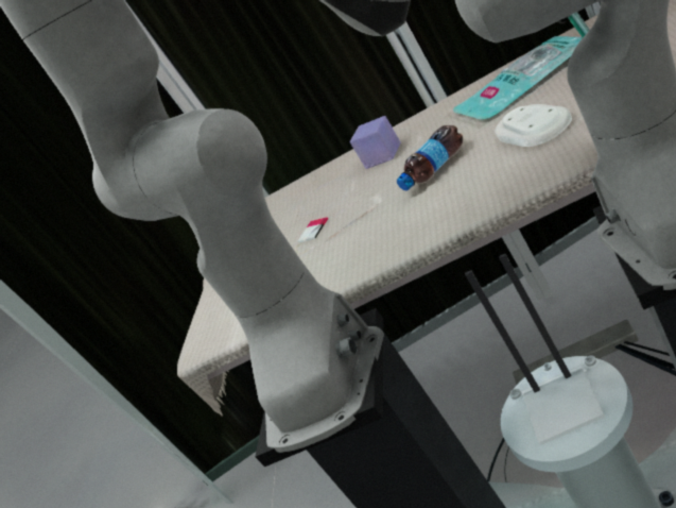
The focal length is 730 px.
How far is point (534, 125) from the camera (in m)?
1.229
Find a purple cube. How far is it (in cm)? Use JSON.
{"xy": [371, 152], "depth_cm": 149.9}
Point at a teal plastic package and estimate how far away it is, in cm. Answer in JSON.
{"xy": [521, 72], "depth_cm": 144.6}
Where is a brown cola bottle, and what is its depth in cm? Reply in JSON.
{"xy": [420, 170], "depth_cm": 129.9}
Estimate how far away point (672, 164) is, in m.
0.784
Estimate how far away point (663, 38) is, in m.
0.753
